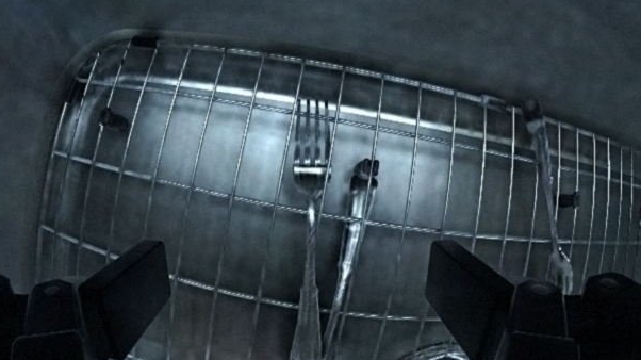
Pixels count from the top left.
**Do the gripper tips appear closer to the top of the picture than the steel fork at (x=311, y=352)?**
Yes.

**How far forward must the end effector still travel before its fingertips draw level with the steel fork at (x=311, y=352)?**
Estimated 5.2 cm.

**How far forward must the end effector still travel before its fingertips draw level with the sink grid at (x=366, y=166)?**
Estimated 8.5 cm.

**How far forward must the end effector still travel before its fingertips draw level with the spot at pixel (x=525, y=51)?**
Estimated 5.0 cm.

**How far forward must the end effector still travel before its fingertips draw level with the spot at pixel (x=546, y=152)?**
Estimated 7.5 cm.

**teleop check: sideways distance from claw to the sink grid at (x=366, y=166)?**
It comes to 4.2 cm to the right.

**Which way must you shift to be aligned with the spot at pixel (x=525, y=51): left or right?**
Right, I think.

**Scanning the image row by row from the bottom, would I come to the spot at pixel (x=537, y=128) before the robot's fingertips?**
No.

